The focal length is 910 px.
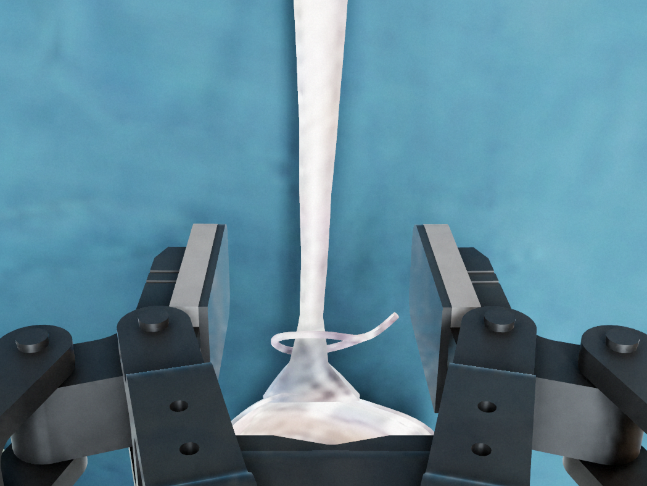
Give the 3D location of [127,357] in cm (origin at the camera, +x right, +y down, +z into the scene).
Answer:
(-3.0, 1.8, 13.8)

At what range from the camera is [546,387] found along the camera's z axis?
14.4 centimetres

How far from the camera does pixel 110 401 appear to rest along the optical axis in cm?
14.4

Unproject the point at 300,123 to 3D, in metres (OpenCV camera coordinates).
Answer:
(-0.005, -0.027, 0.201)

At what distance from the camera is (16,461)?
0.146 metres

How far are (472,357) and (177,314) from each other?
49 mm

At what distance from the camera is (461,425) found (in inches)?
4.59

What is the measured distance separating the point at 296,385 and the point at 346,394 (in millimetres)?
13

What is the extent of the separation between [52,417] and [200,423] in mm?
37

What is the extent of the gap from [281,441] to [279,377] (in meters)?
0.099

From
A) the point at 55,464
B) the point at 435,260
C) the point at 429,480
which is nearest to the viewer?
the point at 429,480

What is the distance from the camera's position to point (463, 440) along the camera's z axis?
0.114 m

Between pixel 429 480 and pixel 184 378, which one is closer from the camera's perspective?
pixel 429 480

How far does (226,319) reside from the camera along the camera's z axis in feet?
0.616

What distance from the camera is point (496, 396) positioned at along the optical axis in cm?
12.2

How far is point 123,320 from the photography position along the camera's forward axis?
148mm

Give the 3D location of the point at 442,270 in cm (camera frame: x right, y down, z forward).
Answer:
(2.2, 0.5, 16.8)

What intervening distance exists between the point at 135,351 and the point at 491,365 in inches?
2.15

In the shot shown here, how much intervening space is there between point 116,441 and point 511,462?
0.068 meters

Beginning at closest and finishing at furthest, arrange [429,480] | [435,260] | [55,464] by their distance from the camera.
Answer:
1. [429,480]
2. [55,464]
3. [435,260]

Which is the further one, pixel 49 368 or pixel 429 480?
pixel 49 368

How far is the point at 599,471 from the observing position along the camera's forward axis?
14.6cm

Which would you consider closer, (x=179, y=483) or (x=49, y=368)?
(x=179, y=483)
